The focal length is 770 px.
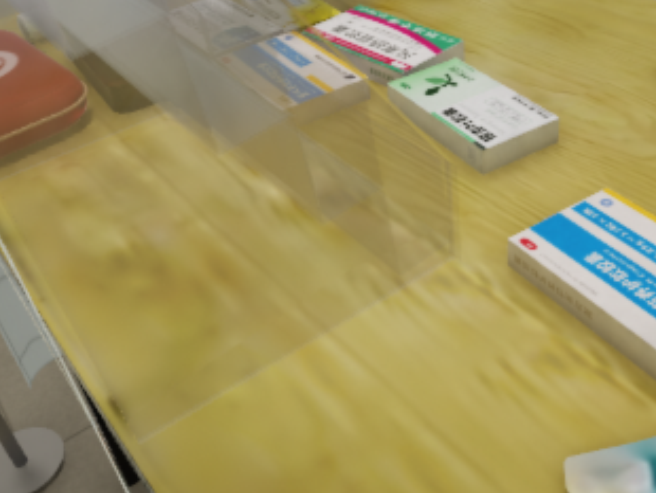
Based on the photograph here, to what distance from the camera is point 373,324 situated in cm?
42.9

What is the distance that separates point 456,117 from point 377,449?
270 mm

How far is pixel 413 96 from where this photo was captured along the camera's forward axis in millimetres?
578

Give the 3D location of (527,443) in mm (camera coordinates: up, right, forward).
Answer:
(-91, 93, 359)

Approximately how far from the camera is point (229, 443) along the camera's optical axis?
380mm

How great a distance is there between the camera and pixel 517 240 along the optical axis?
0.438 m

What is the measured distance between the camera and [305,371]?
1.343 ft

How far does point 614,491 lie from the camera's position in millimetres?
320

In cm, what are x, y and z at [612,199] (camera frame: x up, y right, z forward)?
(2.8, 17.0, 45.5)

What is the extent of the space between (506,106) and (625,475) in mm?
298

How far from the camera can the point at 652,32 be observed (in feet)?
2.150

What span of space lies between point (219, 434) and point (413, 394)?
0.098 m

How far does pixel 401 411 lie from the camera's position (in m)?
0.382

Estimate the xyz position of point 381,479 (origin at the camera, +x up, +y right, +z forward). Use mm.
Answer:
(-105, 25, 354)

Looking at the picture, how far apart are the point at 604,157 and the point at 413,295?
0.185m

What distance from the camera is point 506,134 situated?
522 mm

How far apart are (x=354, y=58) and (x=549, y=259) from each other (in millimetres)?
302

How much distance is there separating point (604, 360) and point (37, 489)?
1.109 m
